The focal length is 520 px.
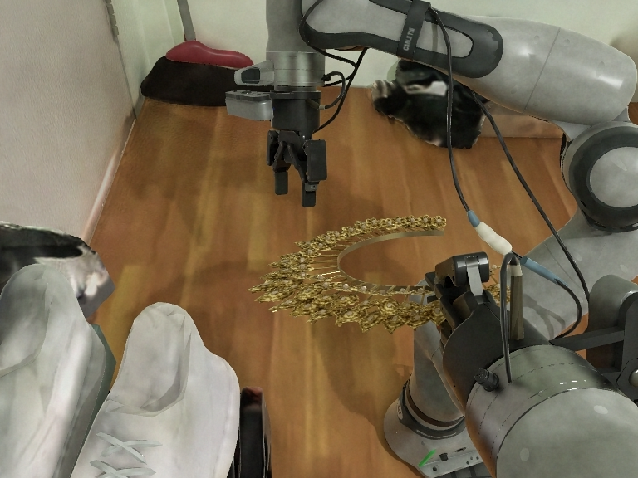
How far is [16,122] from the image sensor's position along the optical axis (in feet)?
3.19

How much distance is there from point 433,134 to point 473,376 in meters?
1.43

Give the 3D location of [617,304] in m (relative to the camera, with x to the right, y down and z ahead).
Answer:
(0.192, 0.042, 0.336)

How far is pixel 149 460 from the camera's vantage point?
0.36 metres

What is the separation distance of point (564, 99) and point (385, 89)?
1.18m

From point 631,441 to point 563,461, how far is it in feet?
0.10

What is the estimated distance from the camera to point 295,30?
0.72 meters

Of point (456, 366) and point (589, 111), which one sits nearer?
point (456, 366)

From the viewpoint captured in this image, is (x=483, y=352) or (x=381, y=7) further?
(x=381, y=7)

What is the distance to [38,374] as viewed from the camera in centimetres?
37.4

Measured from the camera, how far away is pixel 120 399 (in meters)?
0.40

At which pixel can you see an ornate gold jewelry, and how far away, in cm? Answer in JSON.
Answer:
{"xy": [282, 290], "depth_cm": 56.6}

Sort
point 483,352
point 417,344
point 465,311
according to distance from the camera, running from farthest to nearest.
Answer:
point 417,344
point 465,311
point 483,352

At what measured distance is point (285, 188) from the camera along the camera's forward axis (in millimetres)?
875

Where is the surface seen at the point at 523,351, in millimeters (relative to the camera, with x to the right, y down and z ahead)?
(123, 67, 313)

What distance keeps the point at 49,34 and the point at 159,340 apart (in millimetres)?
926

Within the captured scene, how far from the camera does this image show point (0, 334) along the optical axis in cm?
42.5

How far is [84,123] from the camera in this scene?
1.29 metres
